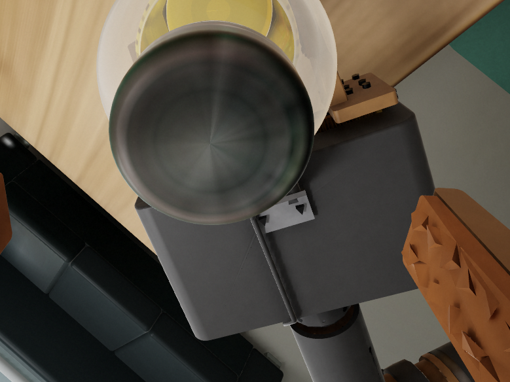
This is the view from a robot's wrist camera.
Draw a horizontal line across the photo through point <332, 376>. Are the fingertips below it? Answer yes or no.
No.
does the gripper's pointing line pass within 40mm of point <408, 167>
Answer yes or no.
no
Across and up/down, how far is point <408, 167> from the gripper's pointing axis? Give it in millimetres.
The in-plane displacement from the gripper axis to point <408, 167> amounts to 88mm to the right and 49mm down.
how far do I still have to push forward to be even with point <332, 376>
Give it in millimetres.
In the gripper's forward direction, the gap from the tips to point <332, 376> measures 118mm.
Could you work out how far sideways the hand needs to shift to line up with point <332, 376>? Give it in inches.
To be in line with point <332, 376>, the fingertips should slide 2.8in to the right.
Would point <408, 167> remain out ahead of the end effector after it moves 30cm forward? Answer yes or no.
no
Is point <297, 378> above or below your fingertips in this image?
Point <297, 378> appears below the fingertips in the image.
